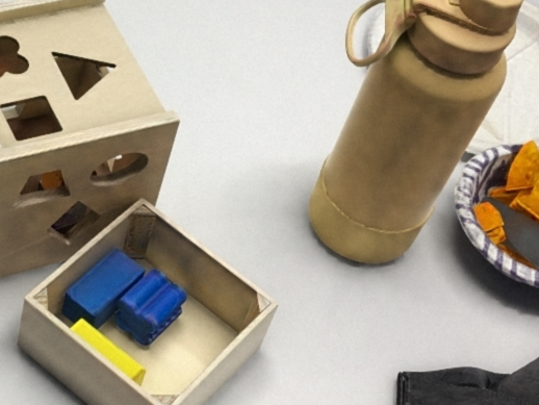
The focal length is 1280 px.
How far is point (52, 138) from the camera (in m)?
0.865
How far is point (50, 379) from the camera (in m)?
0.926
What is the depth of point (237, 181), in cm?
105.9
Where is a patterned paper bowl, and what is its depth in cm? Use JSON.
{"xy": [481, 172], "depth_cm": 106.4}
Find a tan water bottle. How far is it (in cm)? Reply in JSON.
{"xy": [385, 159], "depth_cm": 93.2}
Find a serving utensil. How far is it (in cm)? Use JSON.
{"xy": [533, 246], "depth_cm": 103.7}
